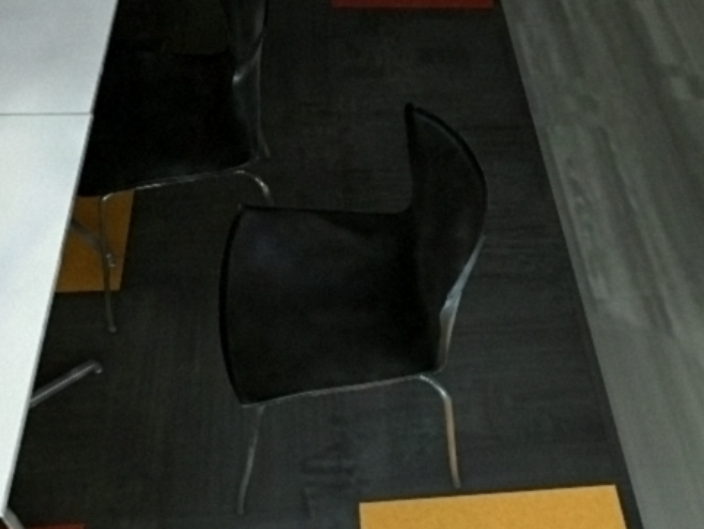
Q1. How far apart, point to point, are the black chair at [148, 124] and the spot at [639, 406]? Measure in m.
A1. 1.41 meters

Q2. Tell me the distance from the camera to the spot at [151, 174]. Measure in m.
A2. 1.82 meters

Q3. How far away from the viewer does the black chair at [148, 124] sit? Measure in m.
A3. 1.96 meters

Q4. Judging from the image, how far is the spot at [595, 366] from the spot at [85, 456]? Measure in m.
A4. 1.28 meters

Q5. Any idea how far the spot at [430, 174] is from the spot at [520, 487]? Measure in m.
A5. 0.81 meters

